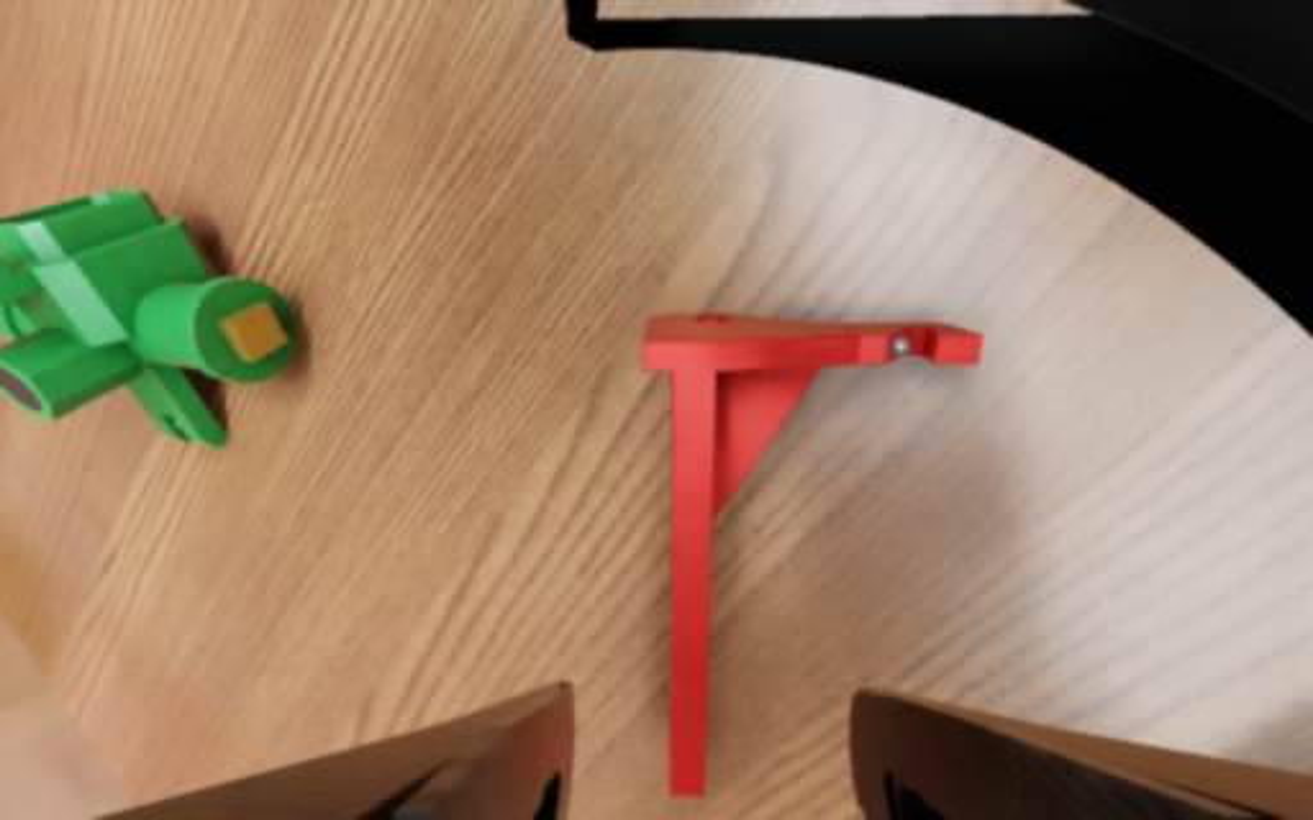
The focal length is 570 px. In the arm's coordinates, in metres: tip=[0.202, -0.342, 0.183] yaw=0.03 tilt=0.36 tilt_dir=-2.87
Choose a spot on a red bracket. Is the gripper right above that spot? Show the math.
Red bracket: pixel (724, 367)
Going straight down, the gripper lands at: (787, 541)
Offset right in the image ≈ -0.010 m
Offset up in the image ≈ 0.053 m
Image right, in the arm's axes = (cos(yaw), sin(yaw)) = (cos(0.03), sin(0.03)) = (1.000, 0.030)
Image up, in the arm's axes = (-sin(yaw), cos(yaw)) = (-0.030, 1.000)
Move = offset right × image right + offset up × image up = -0.010 × (1.000, 0.030) + 0.053 × (-0.030, 1.000) = (-0.012, 0.053) m
Target = tip + move = (0.202, -0.342) + (-0.012, 0.053) = (0.190, -0.289) m
Length of the move = √((-0.012)² + 0.053²) = 0.054 m
Lined up (within 0.02 m)? 0.054 ≥ 0.02, so no
